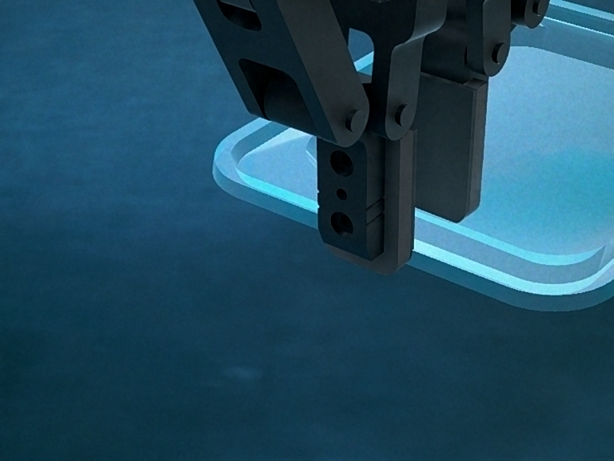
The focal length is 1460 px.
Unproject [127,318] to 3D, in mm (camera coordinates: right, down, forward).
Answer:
(-52, 25, 419)

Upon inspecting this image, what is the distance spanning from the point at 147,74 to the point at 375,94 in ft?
0.84

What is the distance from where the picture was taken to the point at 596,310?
41.9cm

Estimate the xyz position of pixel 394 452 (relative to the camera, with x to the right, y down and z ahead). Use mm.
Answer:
(22, 56, 367)

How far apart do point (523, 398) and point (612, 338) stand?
3.9 centimetres

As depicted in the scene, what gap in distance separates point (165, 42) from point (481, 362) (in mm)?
236

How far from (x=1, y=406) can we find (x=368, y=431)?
97mm

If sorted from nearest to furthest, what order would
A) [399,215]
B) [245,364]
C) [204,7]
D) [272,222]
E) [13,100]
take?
1. [204,7]
2. [399,215]
3. [245,364]
4. [272,222]
5. [13,100]

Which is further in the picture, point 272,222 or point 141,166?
point 141,166

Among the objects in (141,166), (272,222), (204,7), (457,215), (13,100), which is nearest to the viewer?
(204,7)

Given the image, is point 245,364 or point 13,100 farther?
point 13,100

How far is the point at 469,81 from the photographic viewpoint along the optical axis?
34.6cm

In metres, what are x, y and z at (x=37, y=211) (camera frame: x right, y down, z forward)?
(-0.087, -0.006, 0.470)

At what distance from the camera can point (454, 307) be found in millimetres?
421

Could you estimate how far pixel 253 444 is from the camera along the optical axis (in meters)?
0.37

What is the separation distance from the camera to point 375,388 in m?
0.39

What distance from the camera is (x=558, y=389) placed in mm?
388

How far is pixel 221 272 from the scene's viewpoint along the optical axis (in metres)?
0.44

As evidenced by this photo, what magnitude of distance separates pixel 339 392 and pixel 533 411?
0.168ft

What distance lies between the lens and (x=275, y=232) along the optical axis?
0.46 m

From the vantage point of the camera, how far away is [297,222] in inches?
18.18

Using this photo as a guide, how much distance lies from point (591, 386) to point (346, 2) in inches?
5.46

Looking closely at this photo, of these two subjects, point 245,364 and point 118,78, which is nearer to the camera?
point 245,364
